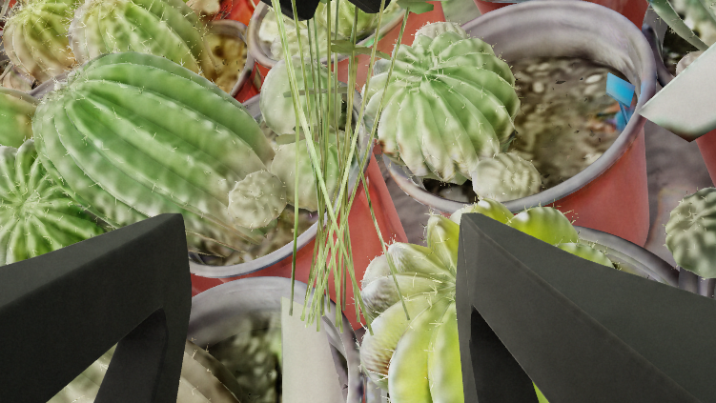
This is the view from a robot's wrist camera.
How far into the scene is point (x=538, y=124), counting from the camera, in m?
0.354 m.

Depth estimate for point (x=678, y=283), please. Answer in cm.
26.7 cm.

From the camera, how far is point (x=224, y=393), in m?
0.315 m.

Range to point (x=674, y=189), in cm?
39.1 cm.

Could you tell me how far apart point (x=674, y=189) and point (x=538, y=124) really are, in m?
0.087 m.

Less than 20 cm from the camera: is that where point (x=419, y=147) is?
Nope.

